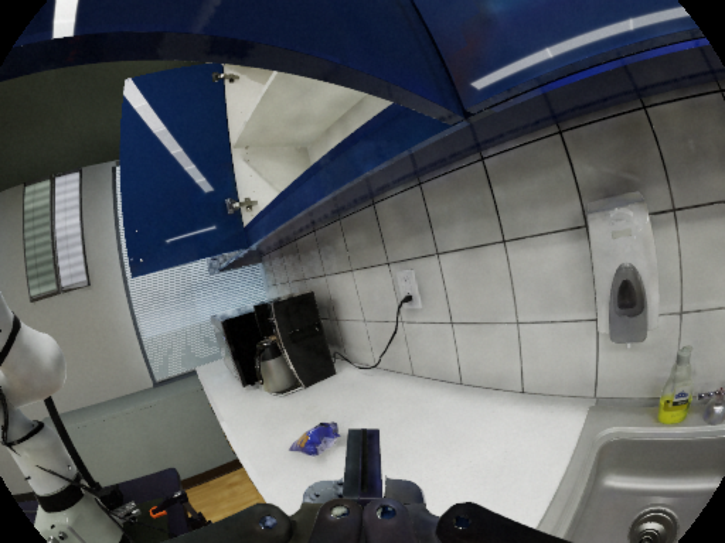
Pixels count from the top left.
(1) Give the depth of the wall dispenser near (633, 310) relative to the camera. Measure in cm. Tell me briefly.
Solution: That's 32.5 centimeters.
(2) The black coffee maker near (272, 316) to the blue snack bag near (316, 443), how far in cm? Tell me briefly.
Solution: 53.3 centimeters or so.
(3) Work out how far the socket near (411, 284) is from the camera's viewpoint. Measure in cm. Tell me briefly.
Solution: Approximately 86.0 centimeters.
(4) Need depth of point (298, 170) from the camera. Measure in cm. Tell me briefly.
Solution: 108.6 centimeters, roughly.
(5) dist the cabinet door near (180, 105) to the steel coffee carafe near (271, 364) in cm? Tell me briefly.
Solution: Looks like 107.5 centimeters.
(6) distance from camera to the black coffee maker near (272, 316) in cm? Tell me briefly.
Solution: Depth: 100.8 centimeters.
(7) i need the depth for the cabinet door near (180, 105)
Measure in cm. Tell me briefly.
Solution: It's 81.0 centimeters away.
